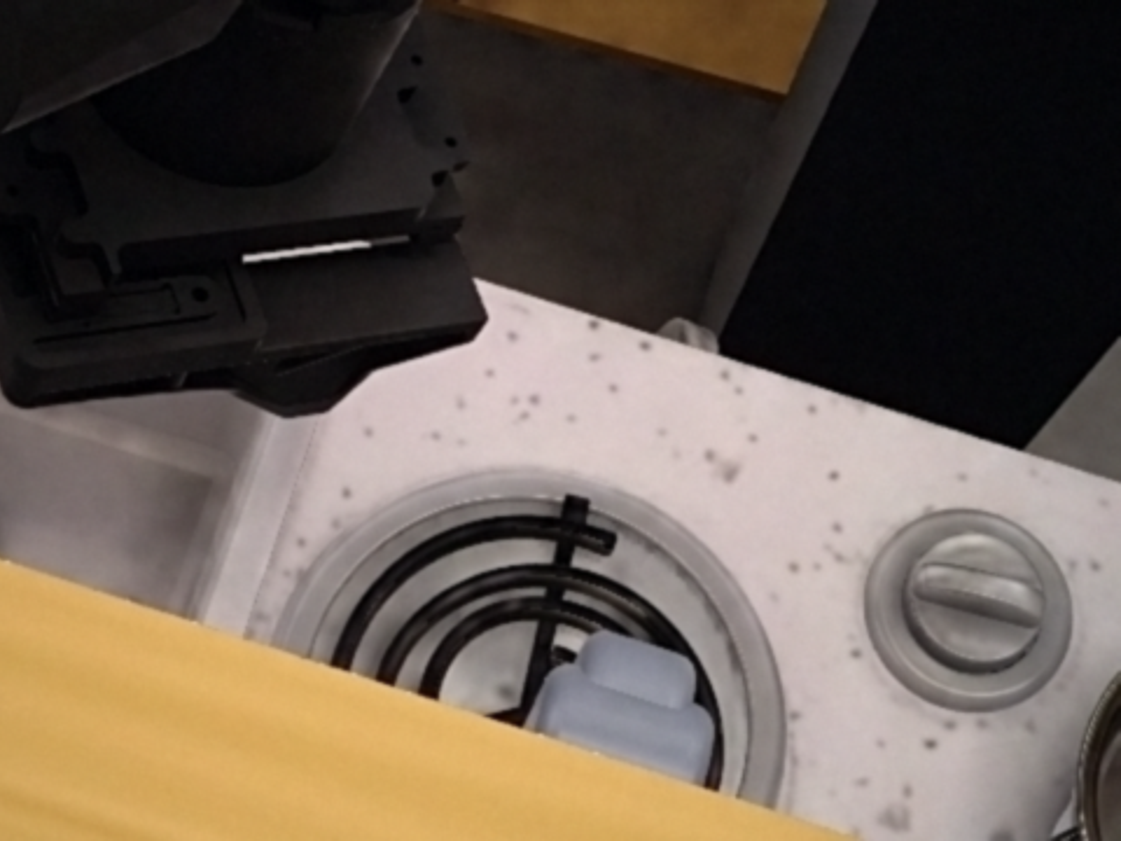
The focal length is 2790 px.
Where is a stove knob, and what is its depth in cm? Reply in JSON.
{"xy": [975, 617], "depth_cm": 71.0}
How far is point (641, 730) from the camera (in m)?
0.282
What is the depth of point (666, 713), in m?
0.284
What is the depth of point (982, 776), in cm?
70.8
